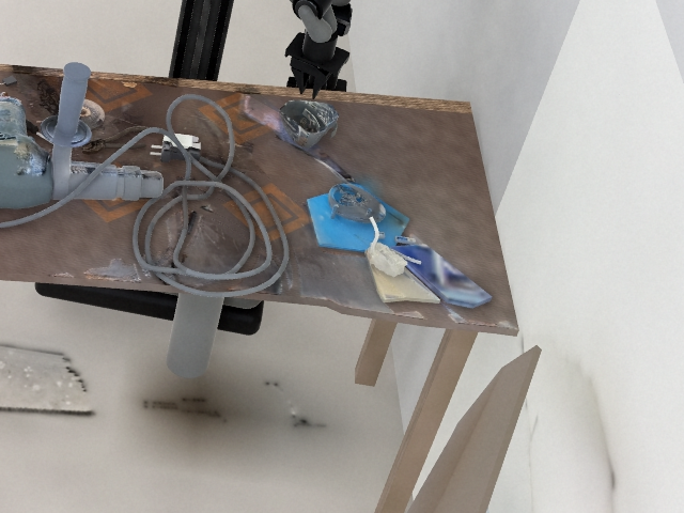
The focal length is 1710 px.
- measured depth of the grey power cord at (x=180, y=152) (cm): 303
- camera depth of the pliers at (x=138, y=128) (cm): 306
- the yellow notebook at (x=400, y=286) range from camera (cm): 294
